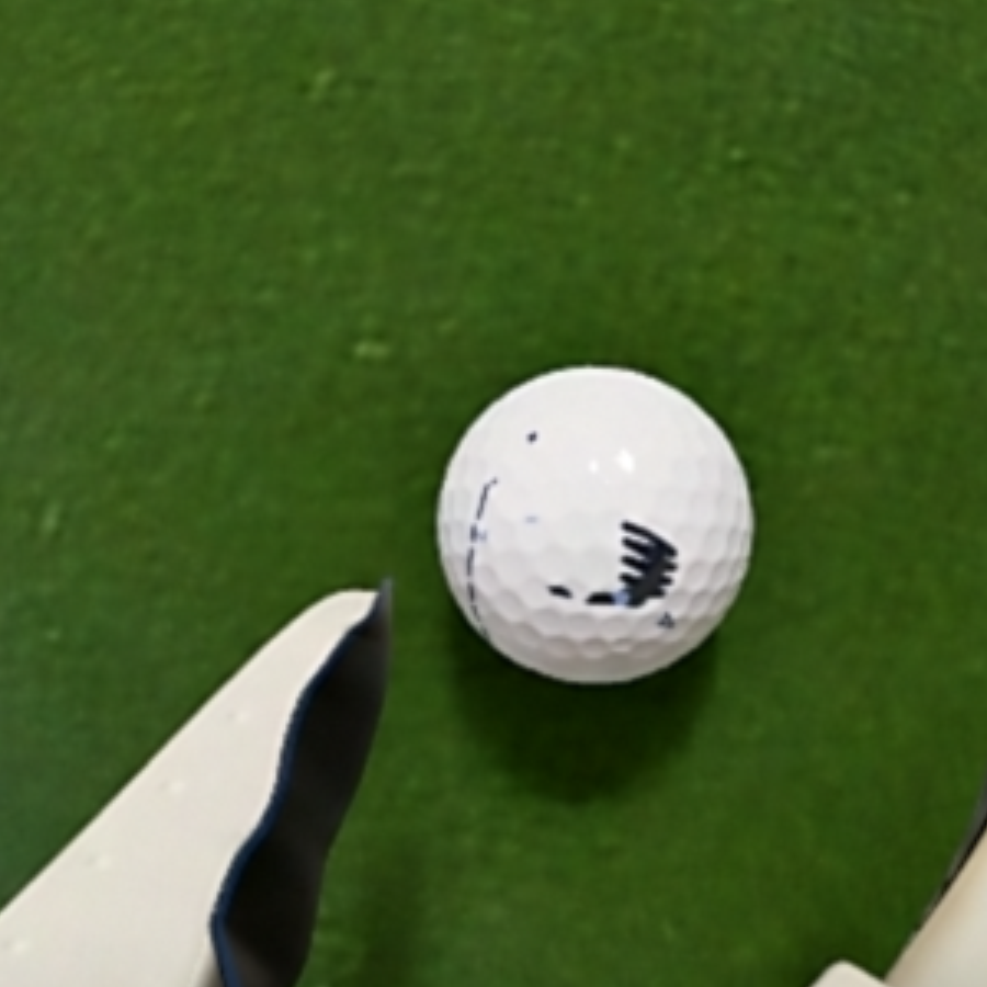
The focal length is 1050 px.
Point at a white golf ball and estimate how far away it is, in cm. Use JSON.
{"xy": [564, 511], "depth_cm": 12.3}
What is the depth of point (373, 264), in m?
0.162
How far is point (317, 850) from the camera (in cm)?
9.0
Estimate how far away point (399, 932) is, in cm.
17.5
